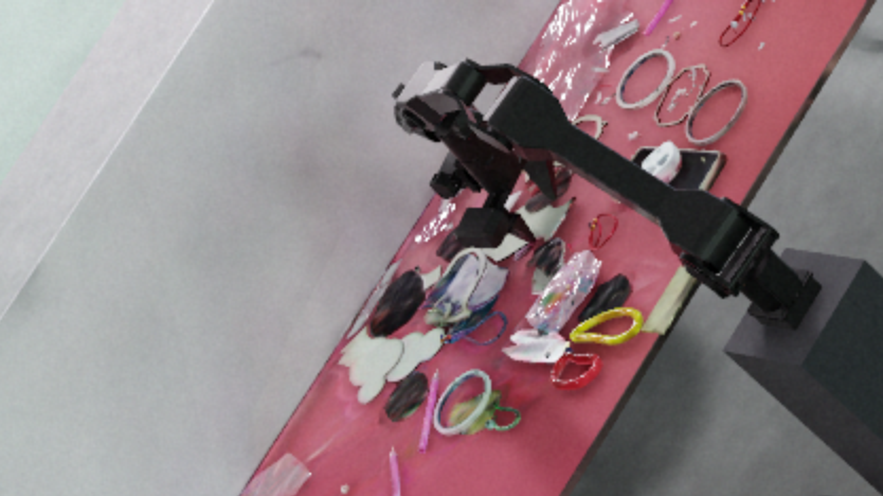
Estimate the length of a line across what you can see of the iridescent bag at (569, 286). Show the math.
True span ≈ 10.8 cm
Edges: (537, 328), (593, 256)
Span in the image = sqrt((593 - 537)^2 + (328 - 256)^2) = 91 px
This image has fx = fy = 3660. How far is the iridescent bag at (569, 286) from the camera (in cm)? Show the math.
Distance from the camera = focal length * true span / span in the image = 3660 * 10.8 / 91 = 434.4 cm
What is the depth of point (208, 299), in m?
4.488
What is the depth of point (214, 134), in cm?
446.2
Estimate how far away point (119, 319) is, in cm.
442.2
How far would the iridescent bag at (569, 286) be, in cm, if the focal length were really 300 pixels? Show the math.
Distance from the camera = focal length * true span / span in the image = 300 * 10.8 / 91 = 35.6 cm
